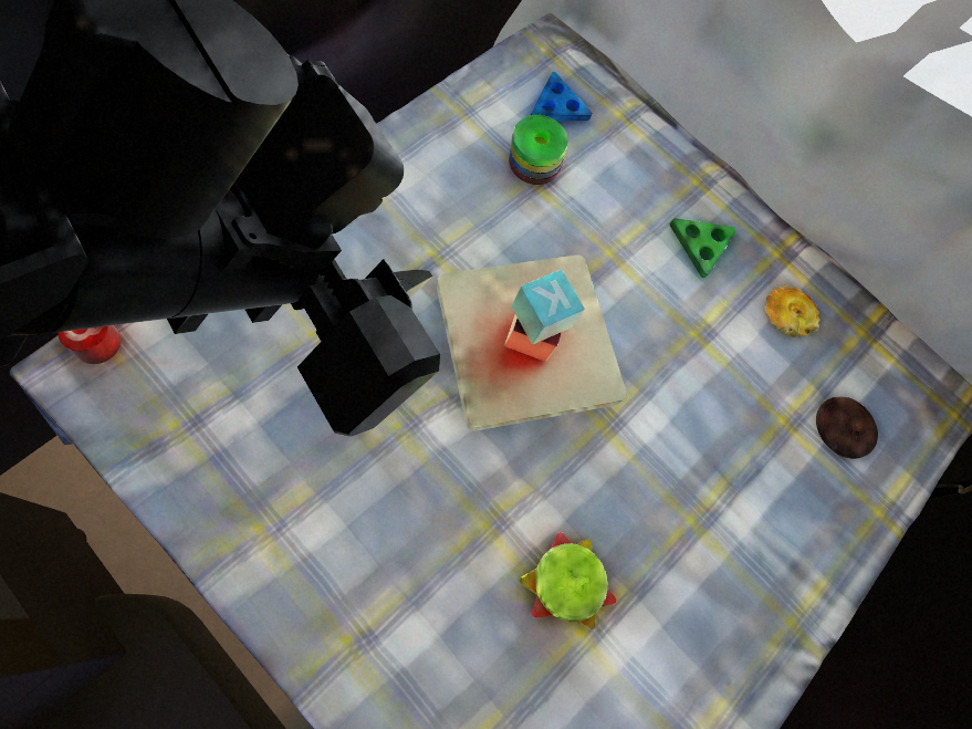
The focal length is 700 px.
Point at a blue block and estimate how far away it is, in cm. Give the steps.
Position in the image: (537, 304)
Edges: (519, 321), (574, 290)
Span in the image = √((574 - 519)² + (321 - 290)²) = 63 px
True span ≈ 4.0 cm
Depth = focal length · true span / span in the image = 700 · 4.0 / 63 = 44.4 cm
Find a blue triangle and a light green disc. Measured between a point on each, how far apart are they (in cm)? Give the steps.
Blue triangle: at (556, 81), depth ≈ 61.1 cm
Light green disc: at (567, 587), depth ≈ 43.3 cm
Offset across the image ≈ 37.1 cm
Depth offset = 61.1 - 43.3 = 17.8 cm
Distance = √(offset across the image² + depth offset²) = √(37.1² + 17.8²) = 41.1 cm
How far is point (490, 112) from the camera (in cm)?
59.9
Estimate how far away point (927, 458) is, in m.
0.521
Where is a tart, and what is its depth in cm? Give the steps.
Position in the image: (787, 304)
Edges: (771, 290), (812, 331)
Span in the image = √((812 - 771)² + (331 - 290)²) = 58 px
True span ≈ 4.3 cm
Depth = focal length · true span / span in the image = 700 · 4.3 / 58 = 51.9 cm
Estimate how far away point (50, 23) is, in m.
0.183
